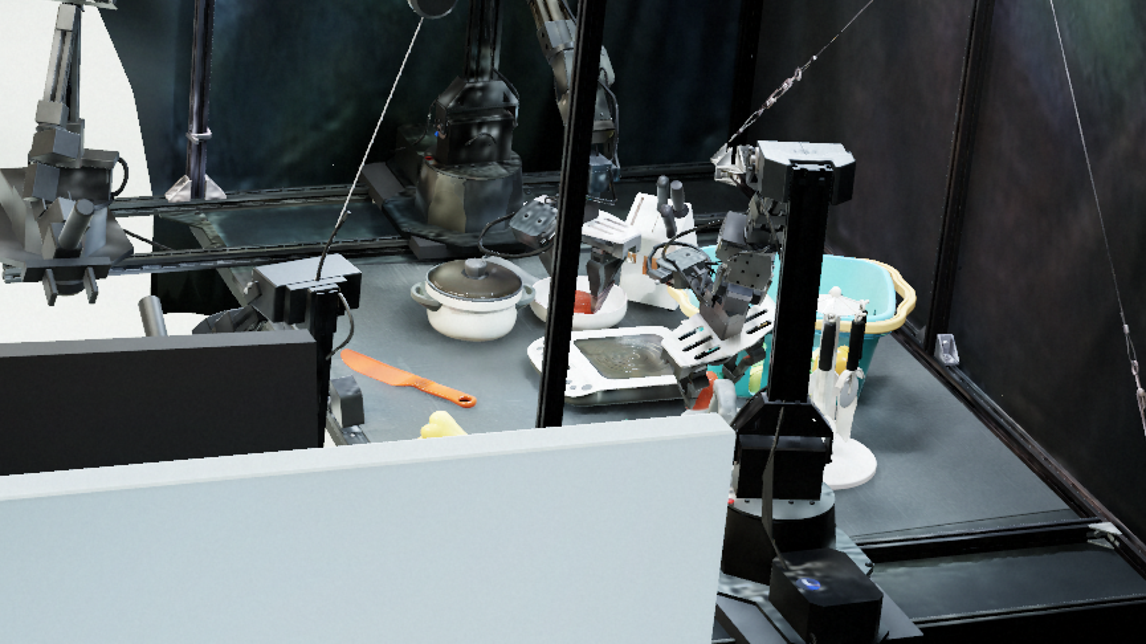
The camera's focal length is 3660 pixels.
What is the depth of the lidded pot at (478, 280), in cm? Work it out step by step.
Physical size ≈ 11.4 cm
Edges: (426, 280), (521, 280)
Apparent size = 521 − 426 = 95 px
Depth = focal length × physical size ÷ apparent size = 3660 × 11.4 ÷ 95 = 439.2 cm
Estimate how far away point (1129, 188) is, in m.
3.95
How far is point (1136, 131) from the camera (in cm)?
393.2
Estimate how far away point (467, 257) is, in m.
4.57
